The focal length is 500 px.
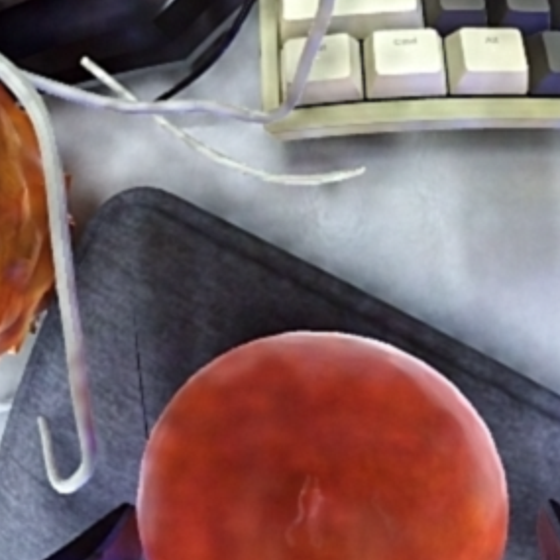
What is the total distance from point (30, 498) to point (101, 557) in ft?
0.290

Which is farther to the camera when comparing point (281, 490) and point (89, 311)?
point (89, 311)

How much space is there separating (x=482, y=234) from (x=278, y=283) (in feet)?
0.223

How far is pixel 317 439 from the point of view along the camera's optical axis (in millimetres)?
70

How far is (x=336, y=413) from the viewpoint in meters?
0.073

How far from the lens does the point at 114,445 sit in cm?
14.8

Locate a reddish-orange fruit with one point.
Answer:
[342, 555]

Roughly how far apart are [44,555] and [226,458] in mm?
131

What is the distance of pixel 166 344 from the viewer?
0.147 meters

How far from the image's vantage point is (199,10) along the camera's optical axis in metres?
0.162

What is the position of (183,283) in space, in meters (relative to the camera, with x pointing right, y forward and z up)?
(-0.029, 0.147, -0.001)

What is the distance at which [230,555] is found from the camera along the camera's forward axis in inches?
2.57

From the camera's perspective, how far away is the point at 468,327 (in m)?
0.151

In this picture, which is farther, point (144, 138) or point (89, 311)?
point (144, 138)

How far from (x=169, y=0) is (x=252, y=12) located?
0.111 feet

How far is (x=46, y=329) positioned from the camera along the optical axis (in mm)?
158

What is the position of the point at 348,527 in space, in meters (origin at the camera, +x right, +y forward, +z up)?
(0.009, 0.063, -0.034)

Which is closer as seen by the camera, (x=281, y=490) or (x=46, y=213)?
(x=281, y=490)
